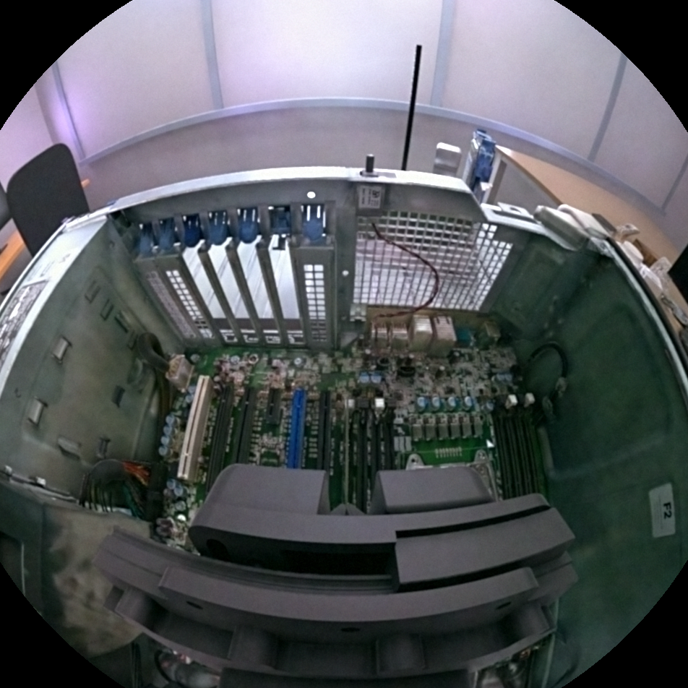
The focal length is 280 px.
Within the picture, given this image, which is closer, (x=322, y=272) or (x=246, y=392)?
(x=322, y=272)

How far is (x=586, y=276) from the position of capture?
14.3 cm

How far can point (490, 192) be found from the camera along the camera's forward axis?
4.289ft

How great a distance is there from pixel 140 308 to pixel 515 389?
0.326m

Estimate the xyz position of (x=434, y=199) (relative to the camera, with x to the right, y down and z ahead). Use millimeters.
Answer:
(54, -86, 144)

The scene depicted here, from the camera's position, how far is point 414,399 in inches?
8.62

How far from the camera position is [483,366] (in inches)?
9.30

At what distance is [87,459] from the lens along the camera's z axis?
11.1cm

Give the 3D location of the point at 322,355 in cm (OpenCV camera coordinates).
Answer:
(-1.8, 1.0, 24.1)

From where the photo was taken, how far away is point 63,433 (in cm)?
9.5

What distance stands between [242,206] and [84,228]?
121 mm

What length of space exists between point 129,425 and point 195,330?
101 millimetres

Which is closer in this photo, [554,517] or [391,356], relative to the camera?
[554,517]

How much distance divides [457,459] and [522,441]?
0.063 m

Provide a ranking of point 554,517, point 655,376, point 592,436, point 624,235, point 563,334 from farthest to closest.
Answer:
point 624,235 → point 563,334 → point 592,436 → point 655,376 → point 554,517

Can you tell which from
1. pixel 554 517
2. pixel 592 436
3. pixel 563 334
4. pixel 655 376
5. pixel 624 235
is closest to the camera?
pixel 554 517

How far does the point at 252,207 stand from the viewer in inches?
5.96

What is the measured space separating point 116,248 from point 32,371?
10.0 centimetres

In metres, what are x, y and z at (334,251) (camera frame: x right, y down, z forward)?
(-0.006, -0.054, 0.158)

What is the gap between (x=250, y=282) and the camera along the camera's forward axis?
32.3 cm

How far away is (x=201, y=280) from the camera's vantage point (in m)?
0.326

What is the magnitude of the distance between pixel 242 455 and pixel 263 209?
16.5 centimetres
